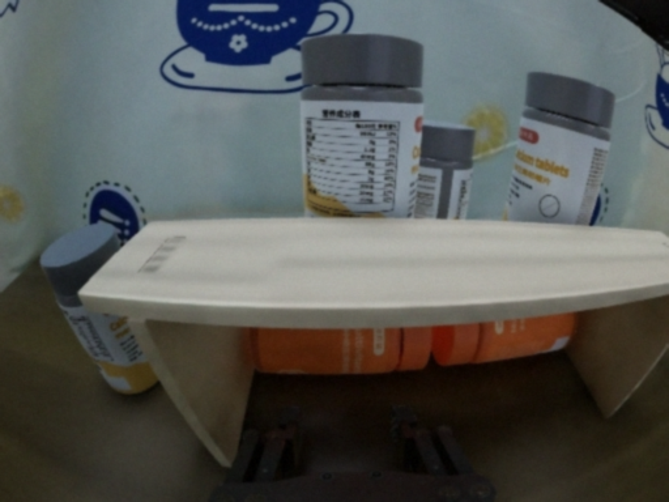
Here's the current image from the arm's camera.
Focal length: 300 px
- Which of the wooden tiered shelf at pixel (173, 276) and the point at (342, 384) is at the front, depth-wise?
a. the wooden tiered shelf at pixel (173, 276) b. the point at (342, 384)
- a.
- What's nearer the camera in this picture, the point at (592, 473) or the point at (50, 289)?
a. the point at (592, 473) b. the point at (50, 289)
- a.
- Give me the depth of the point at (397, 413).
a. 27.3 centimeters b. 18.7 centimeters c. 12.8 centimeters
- c.
